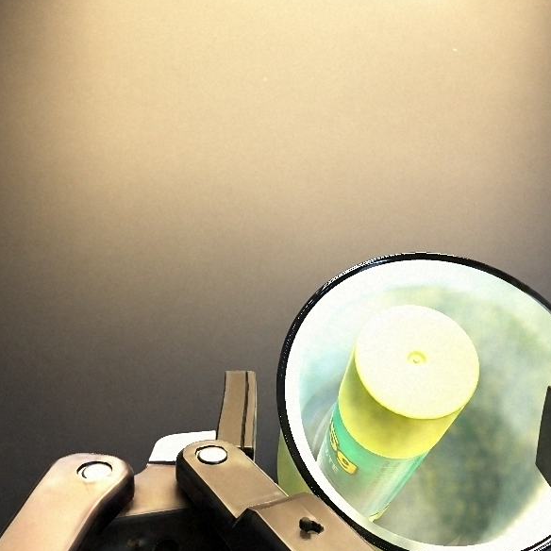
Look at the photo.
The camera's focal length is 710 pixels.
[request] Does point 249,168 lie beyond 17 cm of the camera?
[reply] yep
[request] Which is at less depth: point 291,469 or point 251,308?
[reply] point 291,469
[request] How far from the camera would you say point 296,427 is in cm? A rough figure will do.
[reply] 20 cm
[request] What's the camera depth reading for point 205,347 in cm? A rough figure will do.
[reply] 30 cm
